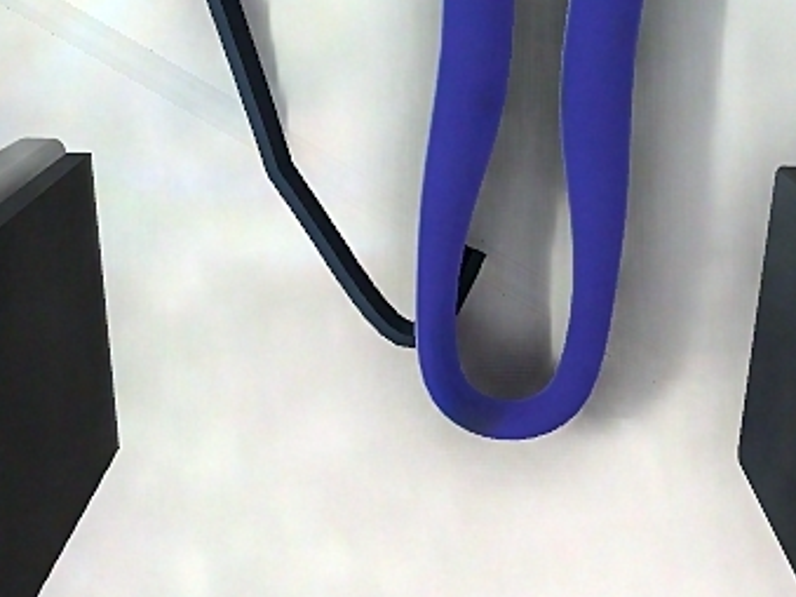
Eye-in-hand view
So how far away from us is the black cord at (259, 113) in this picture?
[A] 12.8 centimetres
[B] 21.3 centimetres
A
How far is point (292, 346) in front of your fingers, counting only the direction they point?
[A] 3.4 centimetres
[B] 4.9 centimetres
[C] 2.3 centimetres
A
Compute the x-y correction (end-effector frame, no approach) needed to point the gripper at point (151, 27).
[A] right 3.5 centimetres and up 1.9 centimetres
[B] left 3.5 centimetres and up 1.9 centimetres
B
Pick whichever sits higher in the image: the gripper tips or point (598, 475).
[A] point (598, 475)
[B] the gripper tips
B
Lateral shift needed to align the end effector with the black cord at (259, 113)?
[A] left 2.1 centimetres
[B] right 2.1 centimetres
A
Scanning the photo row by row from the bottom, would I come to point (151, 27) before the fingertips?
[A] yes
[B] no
B
